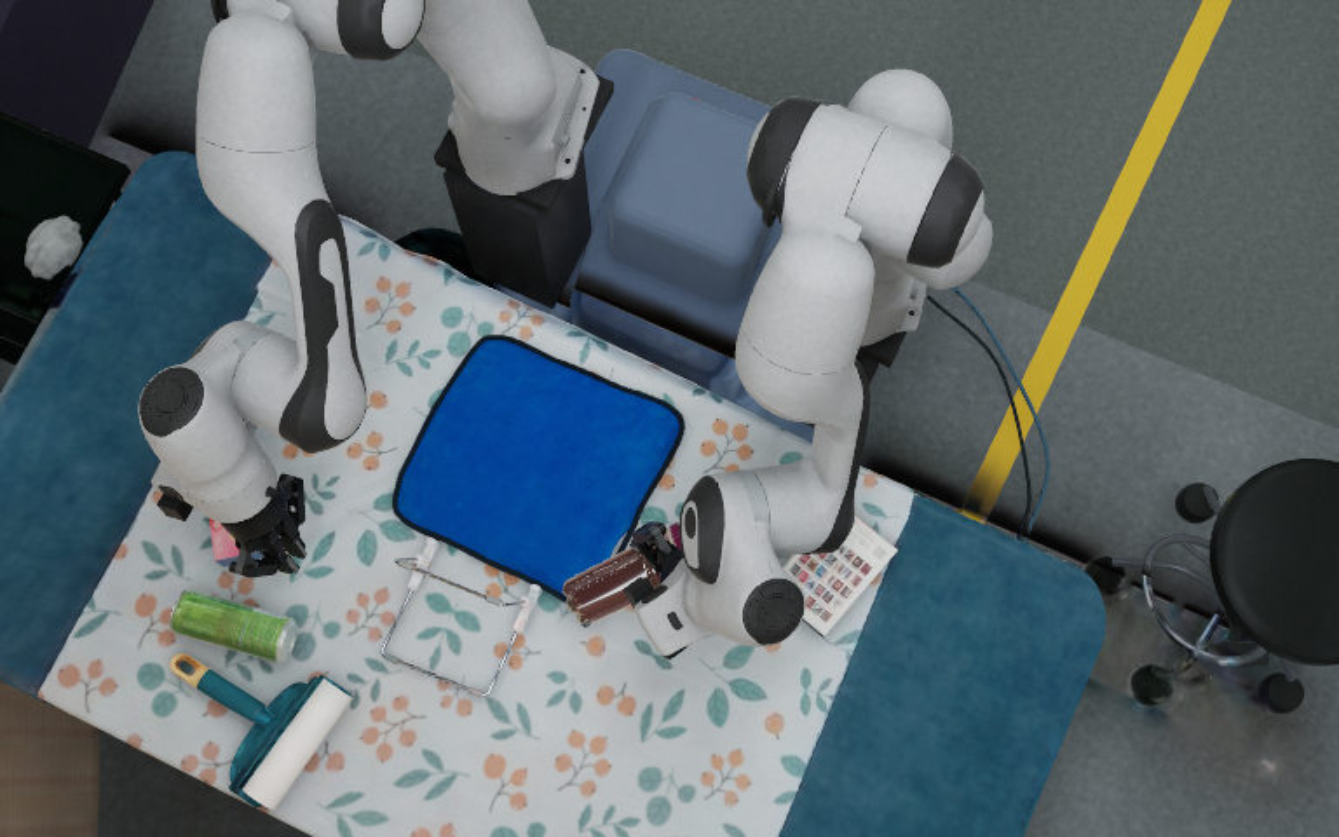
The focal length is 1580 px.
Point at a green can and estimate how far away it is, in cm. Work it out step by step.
Pixel: (203, 611)
Edges: (172, 608), (294, 643)
Apparent size = sqrt((294 - 172)^2 + (643 - 608)^2) = 127 px
Real size ≈ 15.2 cm
Distance from the camera = focal length * real size / apparent size = 1580 * 15.2 / 127 = 189.1 cm
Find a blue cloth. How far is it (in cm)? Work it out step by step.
Pixel: (560, 482)
Edges: (429, 412), (641, 514)
Apparent size = sqrt((641 - 429)^2 + (514 - 412)^2) = 235 px
Real size ≈ 30.5 cm
Distance from the camera = focal length * real size / apparent size = 1580 * 30.5 / 235 = 205.1 cm
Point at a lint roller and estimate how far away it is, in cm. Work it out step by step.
Pixel: (281, 724)
Edges: (172, 658), (311, 756)
Apparent size = sqrt((311 - 172)^2 + (756 - 658)^2) = 170 px
Real size ≈ 21.9 cm
Distance from the camera = focal length * real size / apparent size = 1580 * 21.9 / 170 = 203.5 cm
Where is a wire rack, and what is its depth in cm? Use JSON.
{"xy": [426, 558], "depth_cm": 197.5}
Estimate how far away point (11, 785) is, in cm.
230.2
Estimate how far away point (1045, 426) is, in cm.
282.5
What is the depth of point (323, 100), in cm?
297.9
